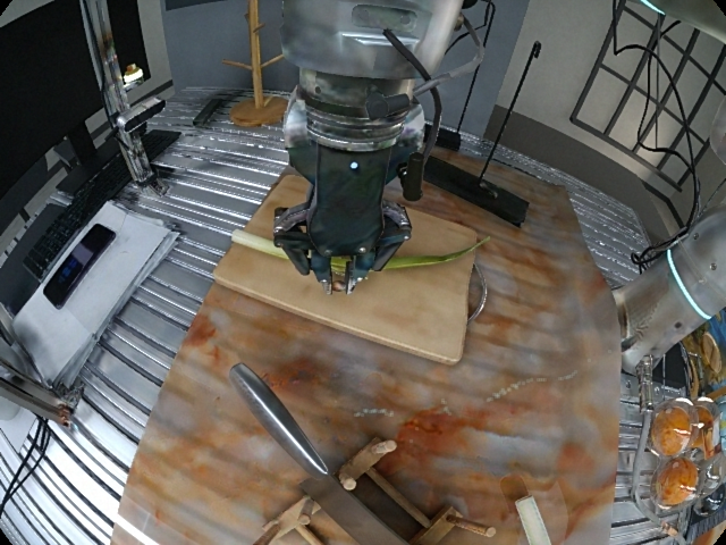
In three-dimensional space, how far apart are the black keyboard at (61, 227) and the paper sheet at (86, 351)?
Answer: 12.2 inches
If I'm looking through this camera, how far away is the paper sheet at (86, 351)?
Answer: 11.1 inches
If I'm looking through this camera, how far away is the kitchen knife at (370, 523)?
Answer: 7.2 inches
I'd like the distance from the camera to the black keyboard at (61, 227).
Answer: 15.2 inches
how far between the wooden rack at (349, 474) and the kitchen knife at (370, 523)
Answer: 3.0 inches
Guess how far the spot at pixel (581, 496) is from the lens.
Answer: 9.7 inches
